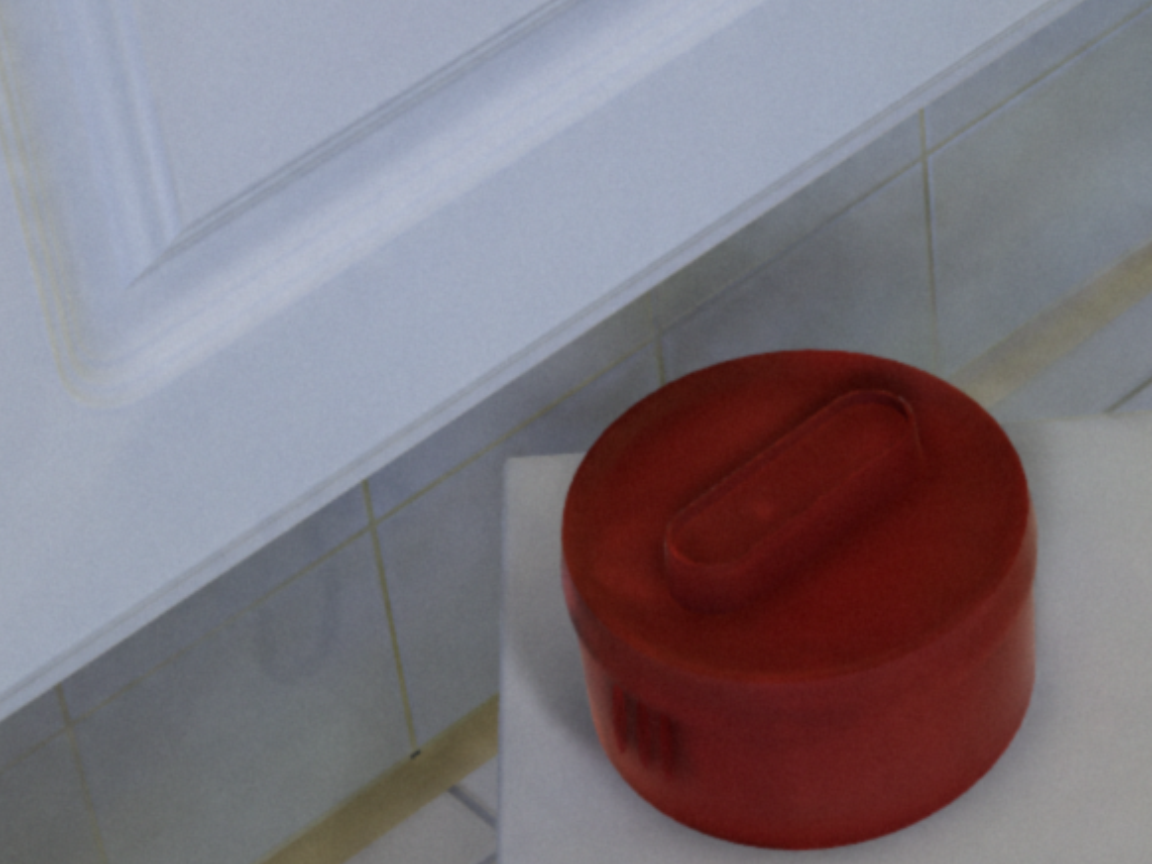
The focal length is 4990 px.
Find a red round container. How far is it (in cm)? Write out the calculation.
Pixel: (736, 516)
Opposite edges: (799, 350), (799, 849)
Apparent size = 849 - 350 = 499 px
Physical size ~ 13.3 cm
Distance from the camera = focal length * physical size / apparent size = 4990 * 13.3 / 499 = 133.0 cm
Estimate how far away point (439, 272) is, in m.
0.929
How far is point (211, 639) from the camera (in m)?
1.441
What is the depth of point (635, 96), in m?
0.942
